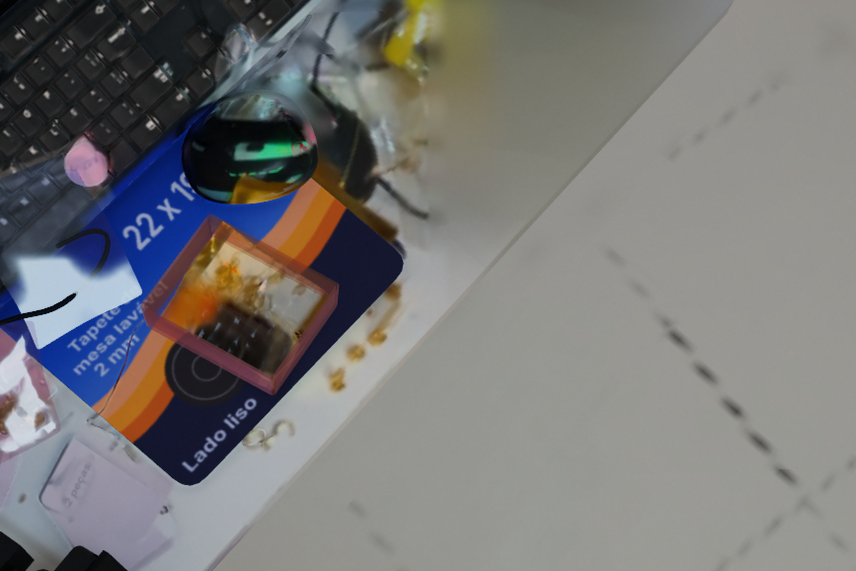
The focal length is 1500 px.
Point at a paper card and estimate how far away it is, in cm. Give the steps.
Pixel: (116, 507)
Edge pixels: (48, 477), (154, 548)
Span in pixels = sqrt((154 - 48)^2 + (548 - 477)^2) = 128 px
Real span ≈ 8.5 cm
Depth = focal length * real span / span in pixels = 1500 * 8.5 / 128 = 99.6 cm
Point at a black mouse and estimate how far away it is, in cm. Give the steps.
Pixel: (234, 148)
Edge pixels: (187, 180), (308, 120)
Span in pixels = sqrt((308 - 187)^2 + (180 - 120)^2) = 135 px
Real span ≈ 9.5 cm
Depth = focal length * real span / span in pixels = 1500 * 9.5 / 135 = 105.6 cm
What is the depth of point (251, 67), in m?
1.079
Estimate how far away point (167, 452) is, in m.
1.006
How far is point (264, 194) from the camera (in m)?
1.041
